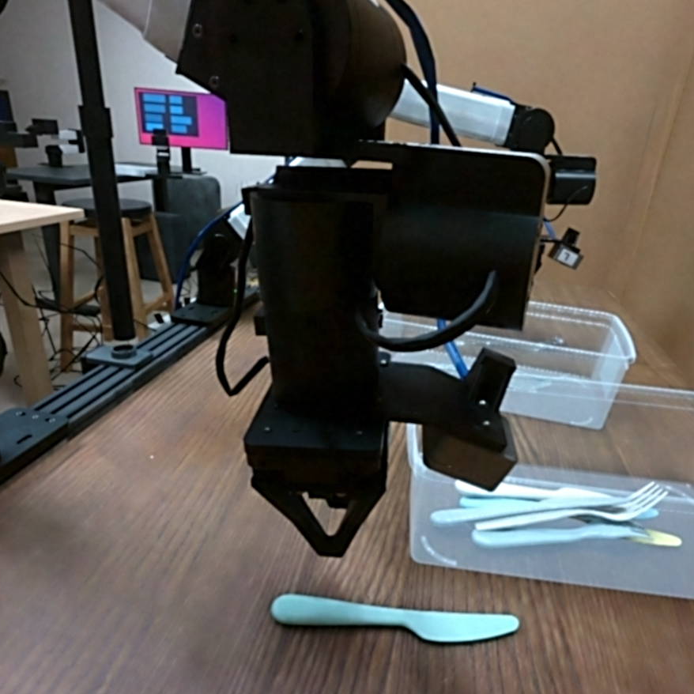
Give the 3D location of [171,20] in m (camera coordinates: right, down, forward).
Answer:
(-0.065, -0.121, 0.198)

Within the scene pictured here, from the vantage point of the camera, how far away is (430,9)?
115.4 centimetres

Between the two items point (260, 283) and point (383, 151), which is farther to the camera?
point (260, 283)

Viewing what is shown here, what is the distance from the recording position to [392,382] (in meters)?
0.269

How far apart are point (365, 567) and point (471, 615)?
0.087 m

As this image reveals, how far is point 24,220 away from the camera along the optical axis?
1.649 meters

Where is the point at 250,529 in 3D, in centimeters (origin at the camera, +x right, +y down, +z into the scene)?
(-8.0, 15.4, 43.0)

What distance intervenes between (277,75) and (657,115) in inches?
46.89

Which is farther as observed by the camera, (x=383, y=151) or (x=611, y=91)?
(x=611, y=91)

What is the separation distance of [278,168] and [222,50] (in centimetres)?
5.0

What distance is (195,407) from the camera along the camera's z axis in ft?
2.015

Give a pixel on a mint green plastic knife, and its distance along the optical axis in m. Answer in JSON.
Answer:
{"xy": [303, 611], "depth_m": 0.347}

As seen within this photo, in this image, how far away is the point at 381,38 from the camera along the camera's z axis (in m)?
0.201

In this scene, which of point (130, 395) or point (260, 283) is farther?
point (130, 395)

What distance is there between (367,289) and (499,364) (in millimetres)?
89

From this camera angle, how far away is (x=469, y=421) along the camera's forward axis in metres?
0.248

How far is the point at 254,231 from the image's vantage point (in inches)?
8.97

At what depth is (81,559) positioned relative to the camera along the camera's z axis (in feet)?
1.290
